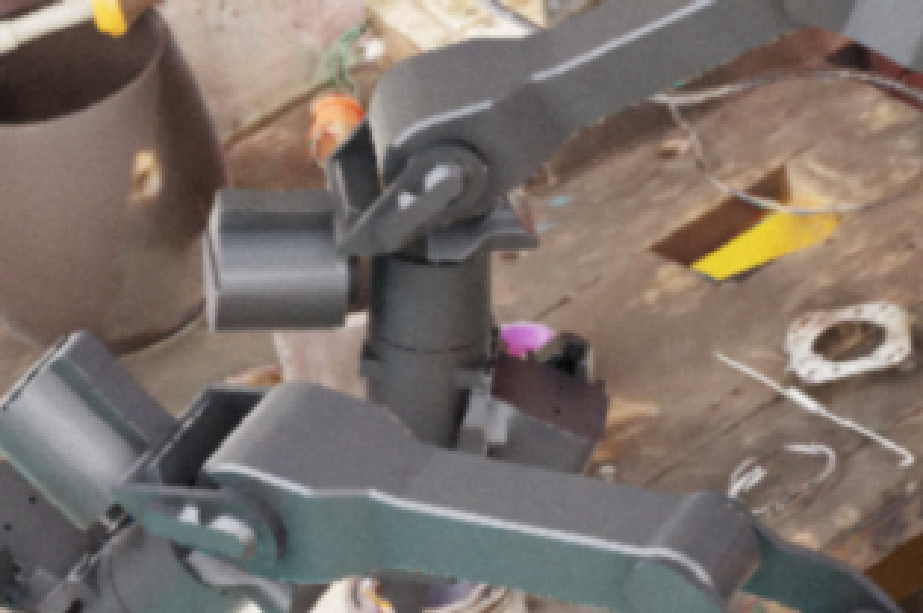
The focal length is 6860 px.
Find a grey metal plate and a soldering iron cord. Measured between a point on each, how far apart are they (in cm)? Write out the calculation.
Grey metal plate: pixel (815, 372), depth ≈ 346.1 cm
Soldering iron cord: pixel (859, 75), depth ≈ 363.5 cm
Gap in the image plane ≈ 17.0 cm
Depth gap = 363.5 − 346.1 = 17.4 cm
Distance = √(gap in the image plane² + depth gap²) = √(17.0² + 17.4²) = 24.3 cm
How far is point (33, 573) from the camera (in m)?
2.822
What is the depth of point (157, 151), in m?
3.577
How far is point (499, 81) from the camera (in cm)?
306.9
